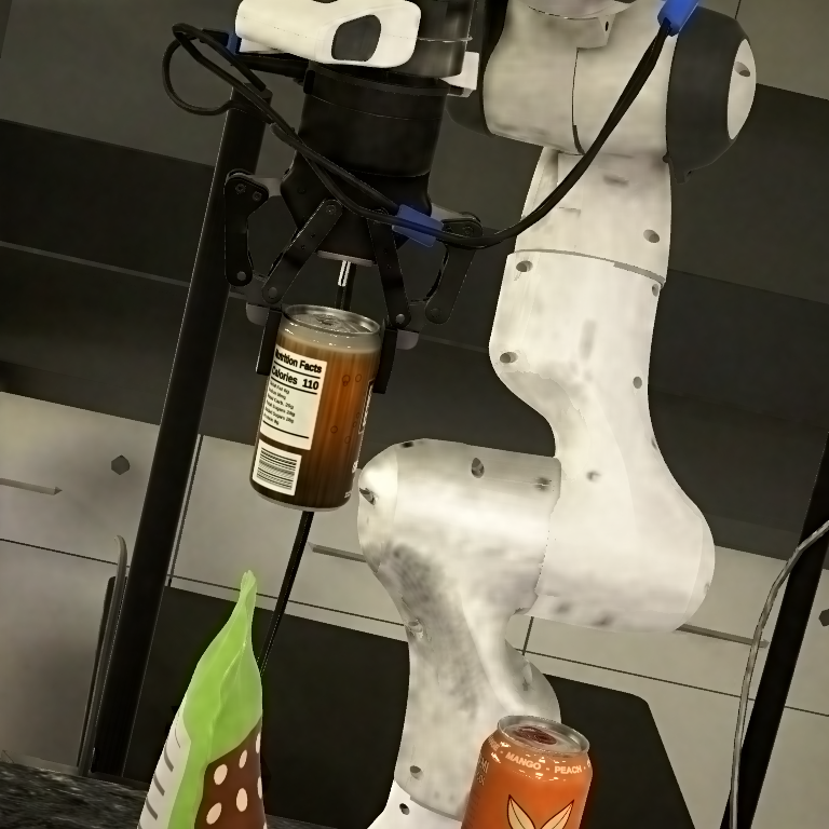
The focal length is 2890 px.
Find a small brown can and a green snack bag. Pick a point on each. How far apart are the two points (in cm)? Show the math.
Small brown can: pixel (313, 355), depth ≈ 155.6 cm
Green snack bag: pixel (216, 788), depth ≈ 159.6 cm
Gap across the image ≈ 24.4 cm
Depth gap = 159.6 - 155.6 = 4.0 cm
Distance = √(gap across the image² + depth gap²) = √(24.4² + 4.0²) = 24.7 cm
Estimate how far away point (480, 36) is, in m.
1.945
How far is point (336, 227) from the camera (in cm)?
155.8
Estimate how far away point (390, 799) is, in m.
2.072
